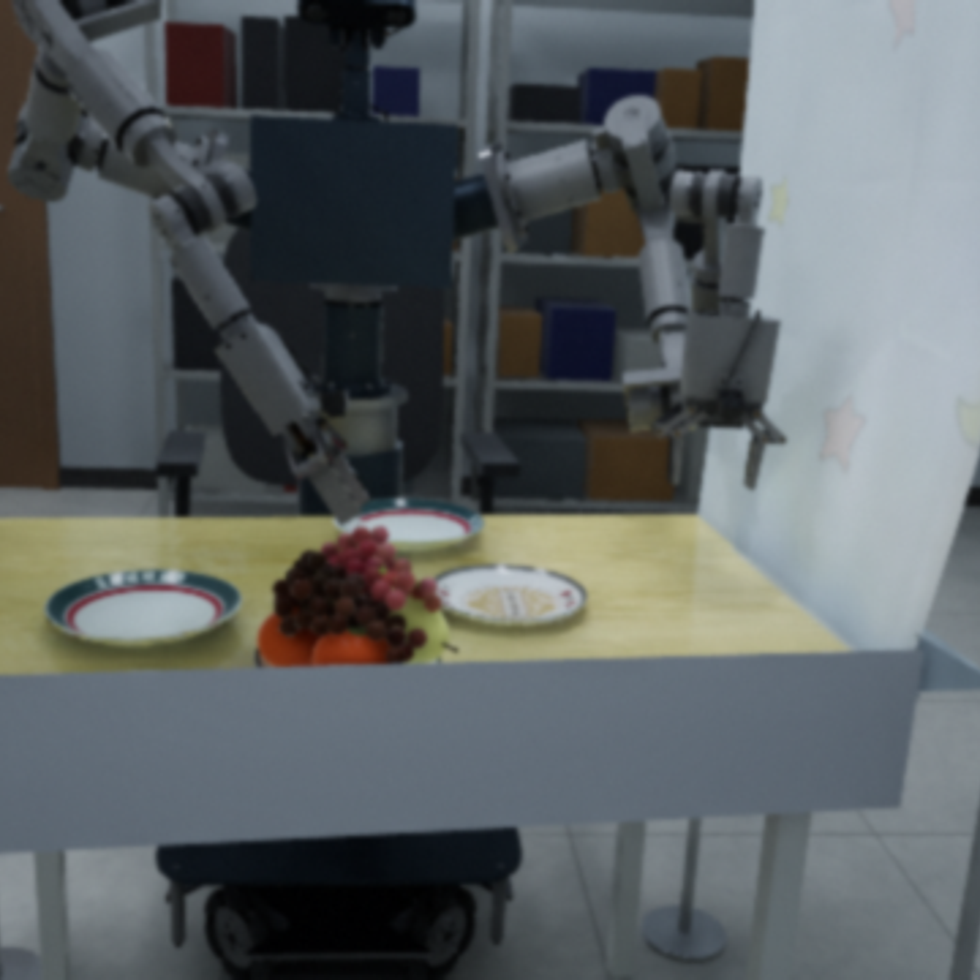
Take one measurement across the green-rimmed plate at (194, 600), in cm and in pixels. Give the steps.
True size ≈ 19.6 cm
Edges: (44, 607), (239, 607)
Size in the image = 239 − 44 = 195 px
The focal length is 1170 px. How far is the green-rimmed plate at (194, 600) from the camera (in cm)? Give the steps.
Distance from the camera = focal length × true size ÷ size in the image = 1170 × 19.6 ÷ 195 = 117.6 cm
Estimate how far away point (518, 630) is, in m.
1.251
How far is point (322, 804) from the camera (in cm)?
105.9
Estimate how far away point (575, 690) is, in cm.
106.9
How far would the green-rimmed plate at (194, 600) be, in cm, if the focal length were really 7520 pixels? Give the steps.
Distance from the camera = focal length × true size ÷ size in the image = 7520 × 19.6 ÷ 195 = 755.9 cm
